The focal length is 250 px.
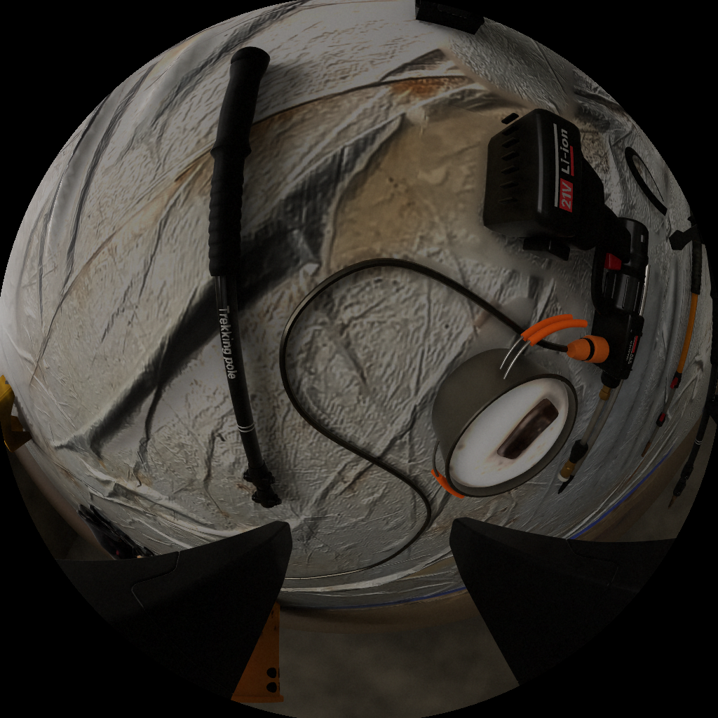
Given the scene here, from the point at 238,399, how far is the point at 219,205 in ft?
0.488

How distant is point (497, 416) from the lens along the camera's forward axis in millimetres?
155

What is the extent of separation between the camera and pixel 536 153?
0.080 meters

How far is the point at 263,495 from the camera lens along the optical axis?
0.241 meters

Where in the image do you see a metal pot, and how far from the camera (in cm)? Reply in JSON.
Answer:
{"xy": [502, 383], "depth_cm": 14.7}

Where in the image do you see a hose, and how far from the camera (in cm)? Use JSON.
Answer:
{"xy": [495, 312], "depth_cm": 17.3}

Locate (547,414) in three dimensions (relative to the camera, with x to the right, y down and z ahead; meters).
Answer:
(0.145, 0.043, 0.152)

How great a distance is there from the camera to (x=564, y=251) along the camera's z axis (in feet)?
0.381

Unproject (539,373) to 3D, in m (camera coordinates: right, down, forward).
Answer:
(0.124, 0.010, 0.141)

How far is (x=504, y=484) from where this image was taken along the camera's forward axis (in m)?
0.190

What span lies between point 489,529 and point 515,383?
4.55 inches

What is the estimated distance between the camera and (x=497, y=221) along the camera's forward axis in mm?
134

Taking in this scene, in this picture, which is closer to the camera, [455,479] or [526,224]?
[526,224]

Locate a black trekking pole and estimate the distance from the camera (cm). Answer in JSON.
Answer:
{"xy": [233, 155], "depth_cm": 11.4}

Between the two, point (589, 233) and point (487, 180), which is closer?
point (589, 233)

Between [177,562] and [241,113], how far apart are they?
221 mm

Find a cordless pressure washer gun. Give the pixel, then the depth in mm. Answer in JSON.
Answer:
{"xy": [561, 217], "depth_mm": 91}

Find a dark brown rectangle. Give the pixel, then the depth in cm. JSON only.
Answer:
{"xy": [523, 431], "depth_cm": 15.8}

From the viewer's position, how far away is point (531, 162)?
3.41 inches

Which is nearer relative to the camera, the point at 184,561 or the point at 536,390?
the point at 184,561

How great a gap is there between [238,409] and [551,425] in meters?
0.266

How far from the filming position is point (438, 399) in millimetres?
203
